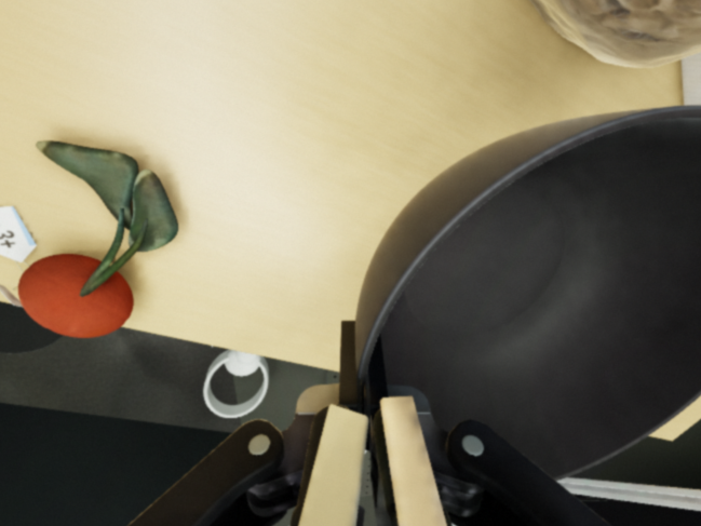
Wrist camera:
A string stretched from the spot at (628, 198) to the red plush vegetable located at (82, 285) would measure 0.374 m.
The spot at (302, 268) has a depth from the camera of 0.362 m.
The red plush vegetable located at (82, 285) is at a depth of 0.277 m.
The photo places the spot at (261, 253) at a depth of 0.345 m.
